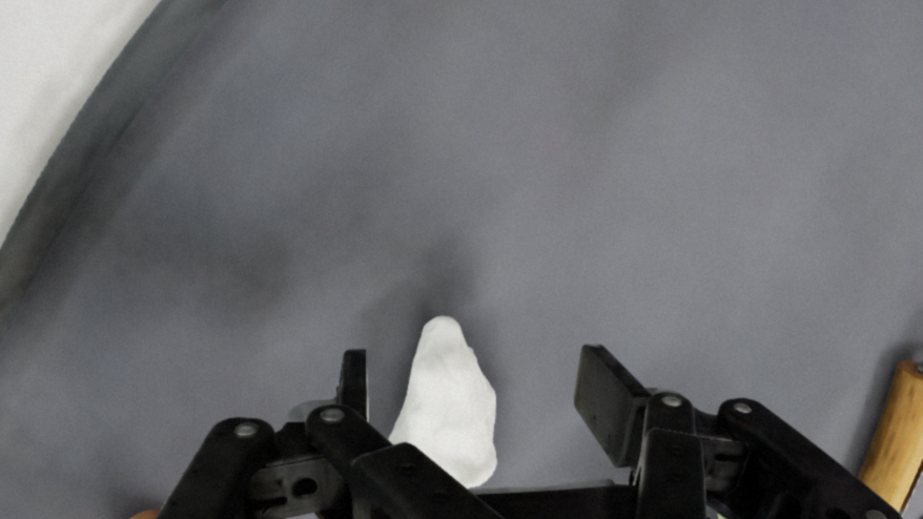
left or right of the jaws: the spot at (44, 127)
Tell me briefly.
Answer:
Left.
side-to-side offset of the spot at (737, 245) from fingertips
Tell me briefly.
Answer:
Around 5 inches to the right.
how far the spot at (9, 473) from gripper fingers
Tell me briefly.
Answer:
I estimate 9 inches.
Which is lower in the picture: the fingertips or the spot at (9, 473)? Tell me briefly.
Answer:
In the picture, the spot at (9, 473) appears lower than the fingertips.
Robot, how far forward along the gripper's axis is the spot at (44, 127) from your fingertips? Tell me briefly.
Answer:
2 inches or so.
